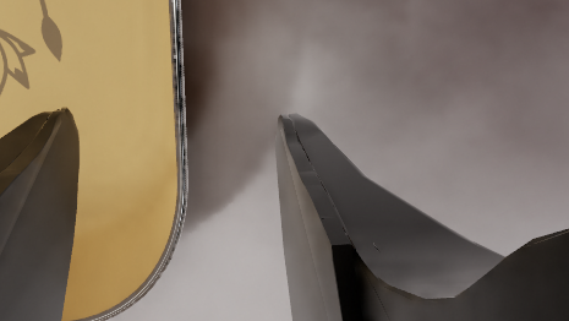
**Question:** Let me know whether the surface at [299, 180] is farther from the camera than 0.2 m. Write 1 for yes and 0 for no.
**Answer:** 0

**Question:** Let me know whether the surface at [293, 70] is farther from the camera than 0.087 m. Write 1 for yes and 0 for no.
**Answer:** 1

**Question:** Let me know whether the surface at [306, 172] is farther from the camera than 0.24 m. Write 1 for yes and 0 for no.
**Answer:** 0

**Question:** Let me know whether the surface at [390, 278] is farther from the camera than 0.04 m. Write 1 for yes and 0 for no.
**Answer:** 1

